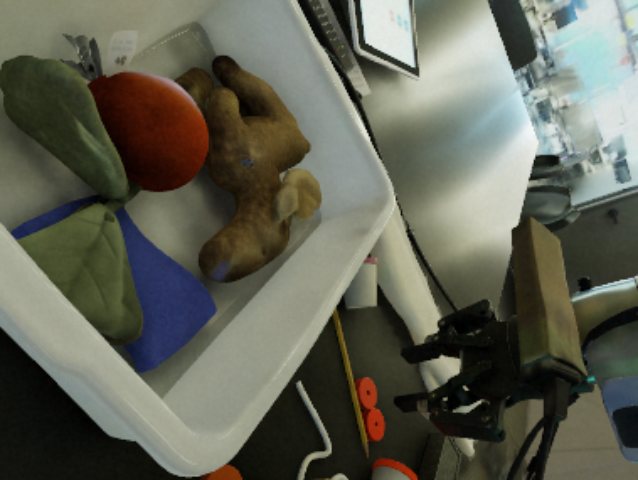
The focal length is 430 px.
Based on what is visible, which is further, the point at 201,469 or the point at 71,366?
the point at 201,469

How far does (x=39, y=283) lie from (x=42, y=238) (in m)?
0.07

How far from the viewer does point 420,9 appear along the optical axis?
4.088 ft

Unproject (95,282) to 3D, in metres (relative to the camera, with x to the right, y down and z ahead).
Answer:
(-0.119, 0.025, 0.249)

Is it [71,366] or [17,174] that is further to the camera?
[17,174]

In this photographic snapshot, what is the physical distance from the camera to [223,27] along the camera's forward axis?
1.488 feet

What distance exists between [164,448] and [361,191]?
344mm

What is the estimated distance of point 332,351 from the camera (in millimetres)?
462

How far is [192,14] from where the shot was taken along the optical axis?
0.43m

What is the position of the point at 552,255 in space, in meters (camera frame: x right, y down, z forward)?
(0.183, 0.013, 0.318)

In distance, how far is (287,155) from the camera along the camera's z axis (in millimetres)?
408

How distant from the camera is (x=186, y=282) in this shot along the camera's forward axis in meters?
0.33

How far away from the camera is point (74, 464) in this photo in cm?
25.4

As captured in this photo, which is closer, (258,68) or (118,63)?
(118,63)

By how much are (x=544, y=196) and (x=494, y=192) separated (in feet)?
2.08

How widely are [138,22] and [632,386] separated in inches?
17.46

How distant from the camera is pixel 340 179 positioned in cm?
48.5
